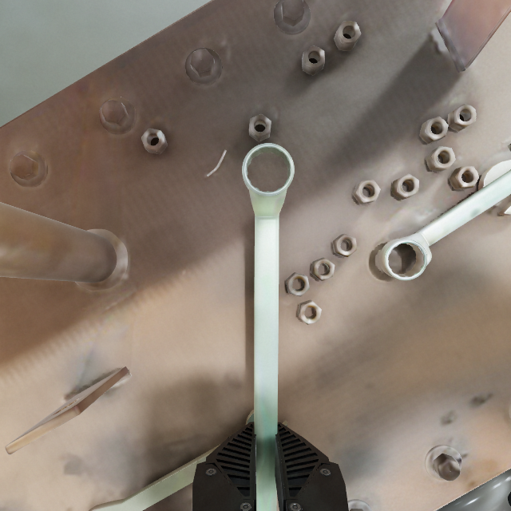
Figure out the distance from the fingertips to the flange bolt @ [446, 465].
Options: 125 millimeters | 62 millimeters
125 millimeters
